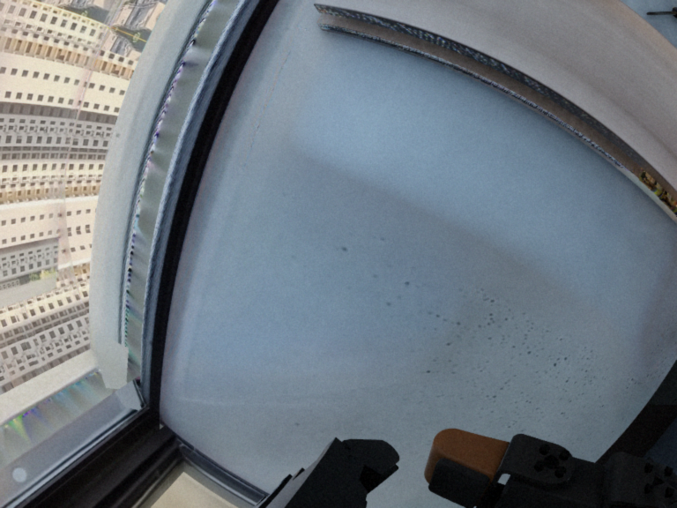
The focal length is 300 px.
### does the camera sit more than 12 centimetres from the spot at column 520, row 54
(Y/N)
Y

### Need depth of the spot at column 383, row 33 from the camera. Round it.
24 centimetres

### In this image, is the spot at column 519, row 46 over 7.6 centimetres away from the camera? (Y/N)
Y

